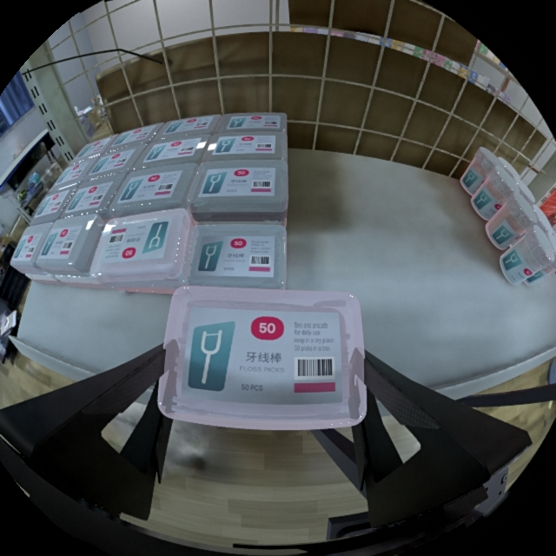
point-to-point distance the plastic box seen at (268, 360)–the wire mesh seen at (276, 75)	0.284 m
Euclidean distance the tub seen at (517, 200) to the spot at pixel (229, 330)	0.352 m
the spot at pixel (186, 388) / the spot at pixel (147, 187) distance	0.180 m
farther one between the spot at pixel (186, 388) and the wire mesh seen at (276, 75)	The wire mesh seen at (276, 75)
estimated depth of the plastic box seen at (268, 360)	0.081 m
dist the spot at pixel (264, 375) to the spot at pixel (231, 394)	0.014 m
